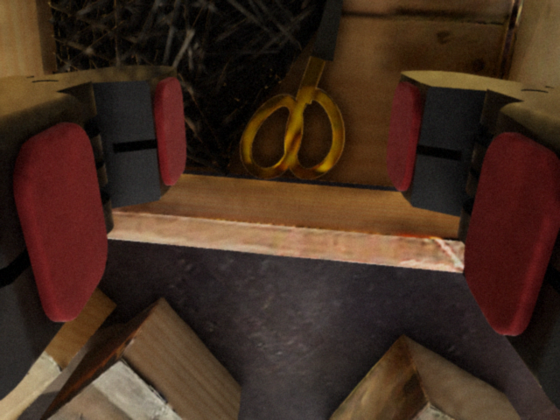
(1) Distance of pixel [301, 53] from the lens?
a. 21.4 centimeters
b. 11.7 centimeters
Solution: a
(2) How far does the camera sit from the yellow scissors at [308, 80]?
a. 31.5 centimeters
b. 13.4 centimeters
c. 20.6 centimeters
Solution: c
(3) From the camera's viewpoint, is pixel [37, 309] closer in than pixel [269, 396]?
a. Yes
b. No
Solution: a
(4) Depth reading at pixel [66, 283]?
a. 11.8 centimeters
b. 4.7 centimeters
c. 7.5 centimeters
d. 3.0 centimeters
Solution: c
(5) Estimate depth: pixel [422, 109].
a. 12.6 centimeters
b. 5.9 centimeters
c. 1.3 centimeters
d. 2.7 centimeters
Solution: a
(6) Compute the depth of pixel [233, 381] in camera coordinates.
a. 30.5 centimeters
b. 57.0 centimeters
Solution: a
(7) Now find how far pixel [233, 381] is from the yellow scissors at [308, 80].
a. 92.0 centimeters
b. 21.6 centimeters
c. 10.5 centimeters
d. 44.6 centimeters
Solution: b
